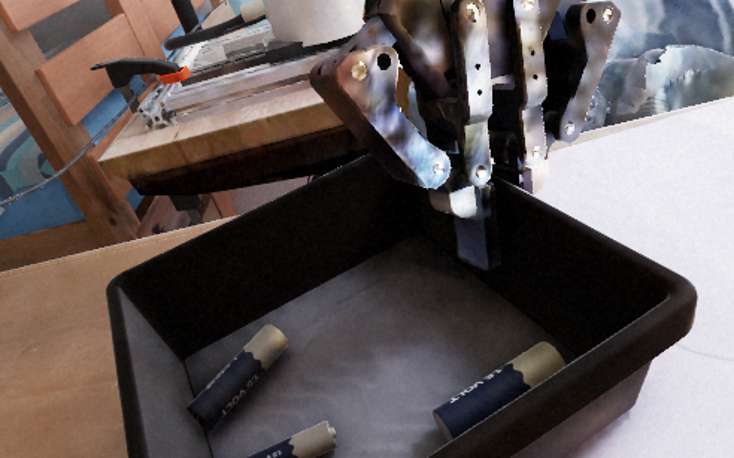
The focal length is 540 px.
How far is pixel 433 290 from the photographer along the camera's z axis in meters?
0.26

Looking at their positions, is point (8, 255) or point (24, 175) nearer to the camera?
point (24, 175)

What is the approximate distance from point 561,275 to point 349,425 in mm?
99

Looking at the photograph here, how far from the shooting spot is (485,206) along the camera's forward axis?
0.22 meters

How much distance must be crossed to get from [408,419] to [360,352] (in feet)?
0.14

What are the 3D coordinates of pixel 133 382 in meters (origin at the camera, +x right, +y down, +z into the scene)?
(-0.080, 0.053, 0.186)

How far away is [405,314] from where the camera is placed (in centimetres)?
25.1

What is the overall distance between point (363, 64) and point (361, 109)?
0.01 meters

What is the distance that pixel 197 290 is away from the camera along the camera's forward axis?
0.853 ft

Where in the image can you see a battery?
(223, 399)

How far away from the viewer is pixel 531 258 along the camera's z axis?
218mm

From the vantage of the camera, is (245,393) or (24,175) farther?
(24,175)

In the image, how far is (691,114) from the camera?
33.3 cm

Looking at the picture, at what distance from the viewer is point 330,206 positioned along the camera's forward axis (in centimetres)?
27.6

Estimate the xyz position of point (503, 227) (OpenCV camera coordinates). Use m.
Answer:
(0.057, -0.001, 0.229)

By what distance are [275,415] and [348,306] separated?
0.210ft

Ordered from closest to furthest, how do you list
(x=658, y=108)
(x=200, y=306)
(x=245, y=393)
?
(x=245, y=393) < (x=200, y=306) < (x=658, y=108)

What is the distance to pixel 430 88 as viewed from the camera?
0.680 feet
